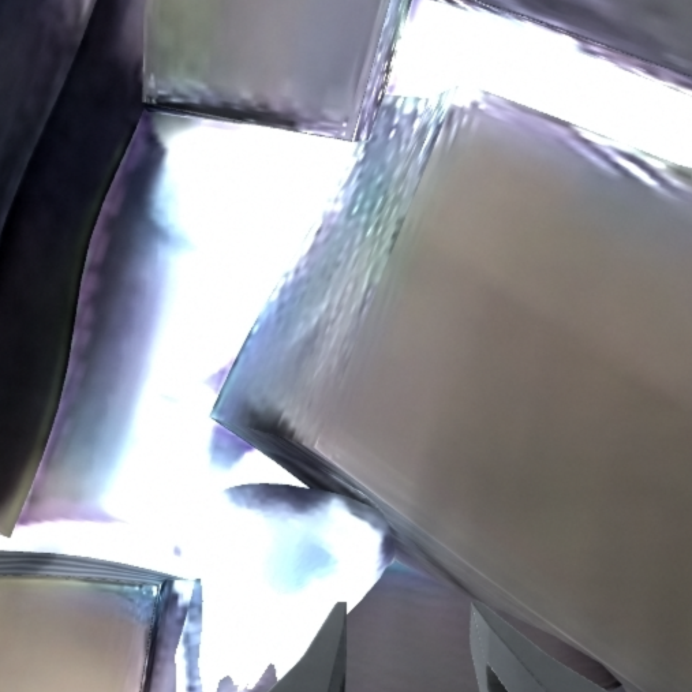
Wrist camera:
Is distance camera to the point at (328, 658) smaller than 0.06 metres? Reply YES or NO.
NO
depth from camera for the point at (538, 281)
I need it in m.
0.163 metres.
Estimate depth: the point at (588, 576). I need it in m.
Its depth is about 0.156 metres.
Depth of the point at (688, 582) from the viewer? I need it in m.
Depth: 0.154 metres.
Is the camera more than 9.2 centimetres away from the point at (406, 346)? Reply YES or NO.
YES
